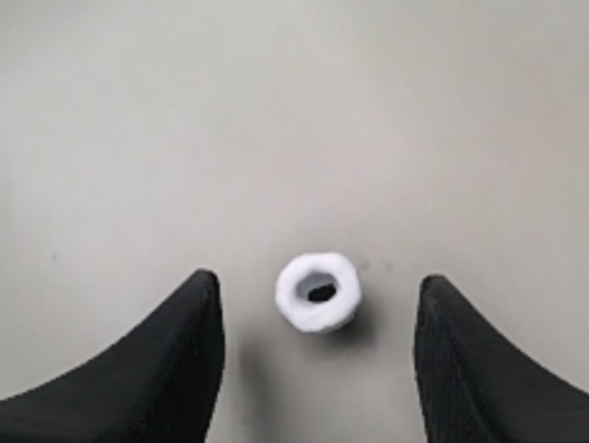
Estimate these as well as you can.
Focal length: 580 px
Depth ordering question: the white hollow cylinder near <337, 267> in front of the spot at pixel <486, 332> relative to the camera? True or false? false
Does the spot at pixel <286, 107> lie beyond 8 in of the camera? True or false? false
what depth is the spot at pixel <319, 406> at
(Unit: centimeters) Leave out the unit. 14.0
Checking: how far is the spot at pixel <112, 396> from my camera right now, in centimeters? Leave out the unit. 7.3
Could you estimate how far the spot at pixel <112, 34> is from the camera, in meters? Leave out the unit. 0.163
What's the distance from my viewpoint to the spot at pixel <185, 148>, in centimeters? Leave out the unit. 15.4
